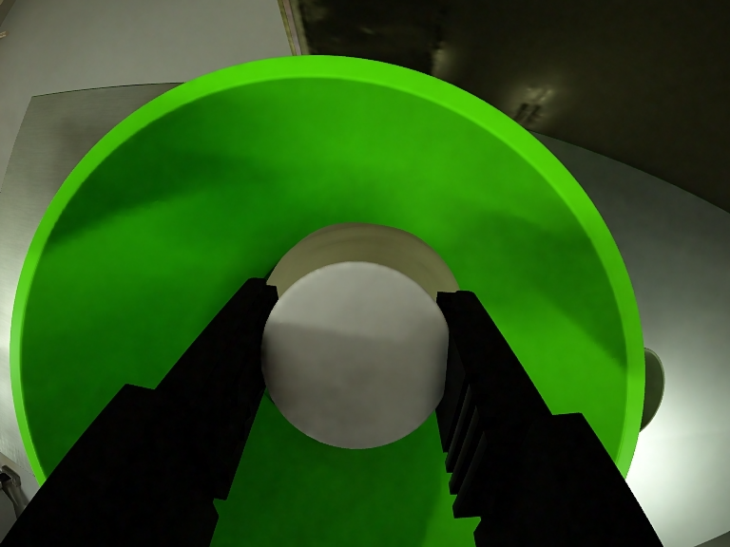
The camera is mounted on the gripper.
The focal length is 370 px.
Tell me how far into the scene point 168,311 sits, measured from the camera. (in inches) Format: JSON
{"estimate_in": 9.8}
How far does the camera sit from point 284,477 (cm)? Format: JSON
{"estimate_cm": 29.4}
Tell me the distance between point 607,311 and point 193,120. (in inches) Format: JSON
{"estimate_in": 7.3}
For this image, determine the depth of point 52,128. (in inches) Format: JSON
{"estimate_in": 17.9}
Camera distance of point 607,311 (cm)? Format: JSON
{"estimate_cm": 12.4}
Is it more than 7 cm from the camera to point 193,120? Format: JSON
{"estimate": true}
